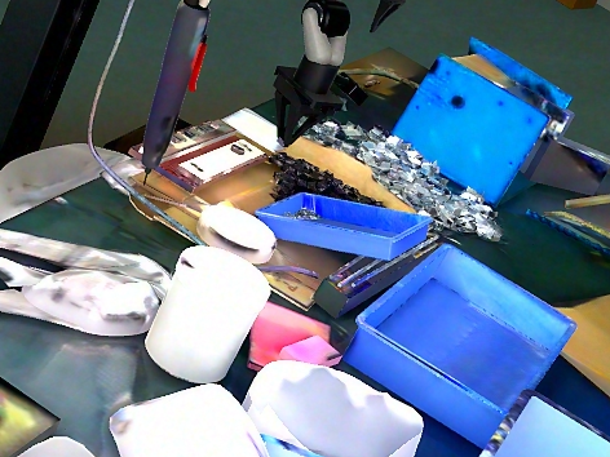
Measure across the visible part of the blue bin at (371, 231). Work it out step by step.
Actual size ≈ 23.8 cm
Opposite edges: (257, 209), (422, 241)
Apparent size = √((422 - 257)² + (241 - 209)²) = 168 px
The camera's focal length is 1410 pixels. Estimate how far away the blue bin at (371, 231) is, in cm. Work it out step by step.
Distance from the camera = focal length × actual size / apparent size = 1410 × 23.8 / 168 = 199.8 cm
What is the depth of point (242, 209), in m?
2.031
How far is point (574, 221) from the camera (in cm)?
267.9
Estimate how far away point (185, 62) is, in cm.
178.6
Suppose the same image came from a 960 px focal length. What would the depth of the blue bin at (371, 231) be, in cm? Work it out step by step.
Distance from the camera = focal length × actual size / apparent size = 960 × 23.8 / 168 = 136.0 cm
